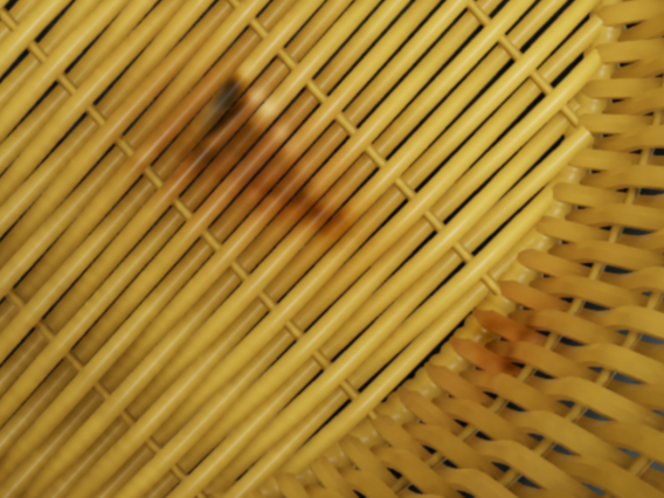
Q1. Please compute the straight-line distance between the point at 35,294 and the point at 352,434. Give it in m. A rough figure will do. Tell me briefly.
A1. Just about 0.05 m.

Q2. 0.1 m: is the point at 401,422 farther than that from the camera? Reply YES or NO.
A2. YES

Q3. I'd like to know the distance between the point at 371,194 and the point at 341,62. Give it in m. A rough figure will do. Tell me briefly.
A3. Around 0.02 m, point to point.

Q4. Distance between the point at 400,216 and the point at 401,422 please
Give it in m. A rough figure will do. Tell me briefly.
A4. About 0.03 m apart.

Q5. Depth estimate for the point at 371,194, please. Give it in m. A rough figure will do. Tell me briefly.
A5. Looks like 0.20 m.

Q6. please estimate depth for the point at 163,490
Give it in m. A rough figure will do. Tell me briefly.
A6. Depth: 0.20 m.

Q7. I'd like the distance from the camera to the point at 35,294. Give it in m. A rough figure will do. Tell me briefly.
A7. Around 0.20 m.

